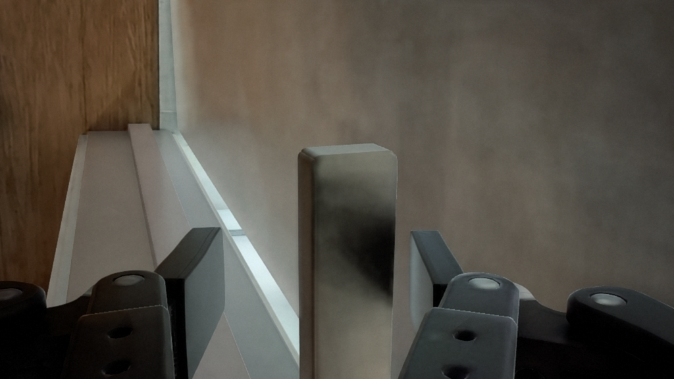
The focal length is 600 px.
Depth reading at pixel [618, 127]? No need to be exact.
Answer: 13 centimeters.
the camera and pixel [32, 297] less than 5.8 centimeters apart?
Answer: No.
Depth difference? pixel [33, 227] vs. pixel [452, 306]. No need to be exact.
Answer: 92 centimeters.
Is the camera more than 8.6 centimeters away from pixel [139, 364]?
Answer: No.
Checking: how far is pixel [305, 106] from my camera right now? No need to be exact.
Answer: 35 centimeters.
